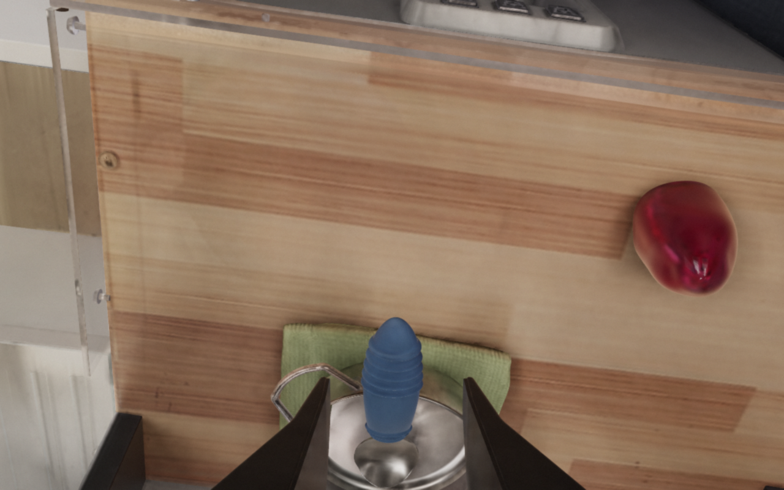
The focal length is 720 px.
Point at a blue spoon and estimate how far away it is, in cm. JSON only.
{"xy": [387, 421], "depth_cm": 29.6}
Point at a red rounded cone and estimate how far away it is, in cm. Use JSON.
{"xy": [682, 217], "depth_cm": 27.1}
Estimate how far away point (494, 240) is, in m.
0.307
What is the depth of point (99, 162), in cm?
29.2
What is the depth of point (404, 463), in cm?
36.1
